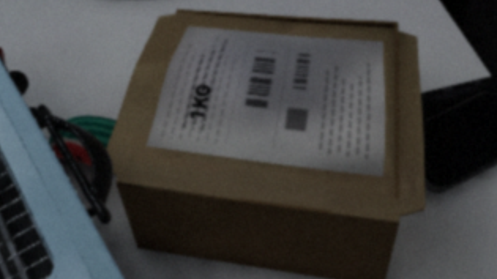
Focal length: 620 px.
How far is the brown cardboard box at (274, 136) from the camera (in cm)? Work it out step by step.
True size ≈ 27.6 cm
Edge pixels: (119, 112), (424, 160)
Apparent size = √((424 − 119)² + (160 − 112)²) = 309 px
Depth = focal length × true size ÷ apparent size = 620 × 27.6 ÷ 309 = 55.4 cm
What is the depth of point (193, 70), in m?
0.628
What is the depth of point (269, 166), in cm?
54.9
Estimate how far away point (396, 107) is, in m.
0.568
